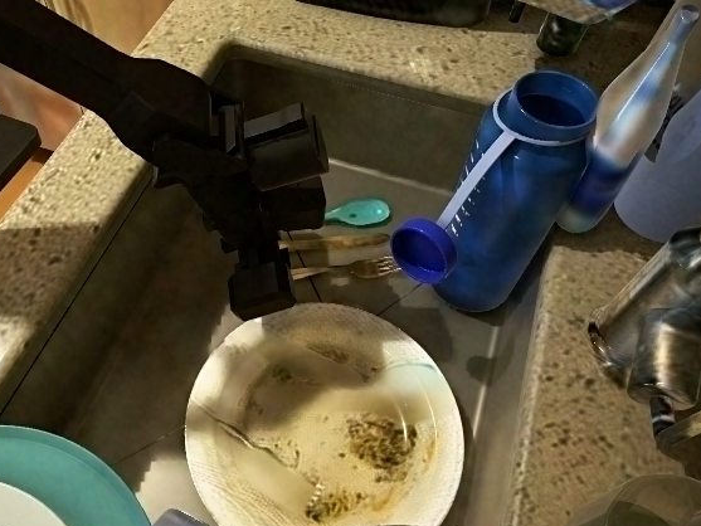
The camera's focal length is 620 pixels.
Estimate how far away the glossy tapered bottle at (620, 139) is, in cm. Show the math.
Real size ≈ 18.5 cm
Edges: (562, 228), (697, 23)
Apparent size = √((697 - 562)² + (228 - 23)²) = 245 px
Distance = focal length × real size / apparent size = 620 × 18.5 / 245 = 46.8 cm
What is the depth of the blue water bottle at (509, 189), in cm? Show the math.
Real size ≈ 9.0 cm
Edges: (463, 169), (558, 211)
Apparent size = √((558 - 463)² + (211 - 169)²) = 104 px
Distance = focal length × real size / apparent size = 620 × 9.0 / 104 = 53.7 cm
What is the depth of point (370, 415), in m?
0.630
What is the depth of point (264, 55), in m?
0.714
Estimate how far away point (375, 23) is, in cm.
72.2
